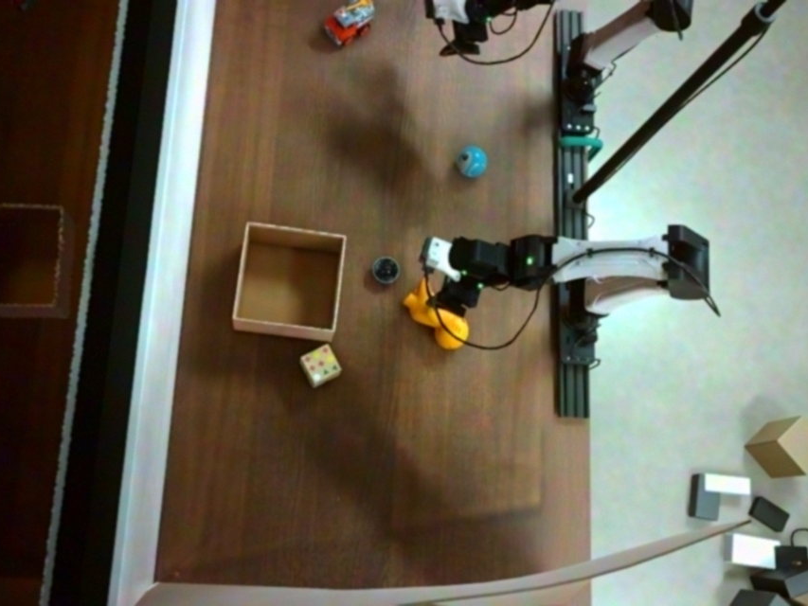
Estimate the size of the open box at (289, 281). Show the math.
True span: about 19.9 cm
Edges: (282, 335), (296, 229)
Span in the image = sqrt((296 - 282)^2 + (335 - 229)^2) = 107 px
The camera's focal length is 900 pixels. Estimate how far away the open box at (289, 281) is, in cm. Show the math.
Distance = focal length * true span / span in the image = 900 * 19.9 / 107 = 167.4 cm
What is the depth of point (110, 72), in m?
1.152
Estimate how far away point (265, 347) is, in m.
1.711
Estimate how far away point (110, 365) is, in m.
1.281
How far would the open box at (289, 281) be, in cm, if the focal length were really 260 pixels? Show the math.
Distance = focal length * true span / span in the image = 260 * 19.9 / 107 = 48.4 cm
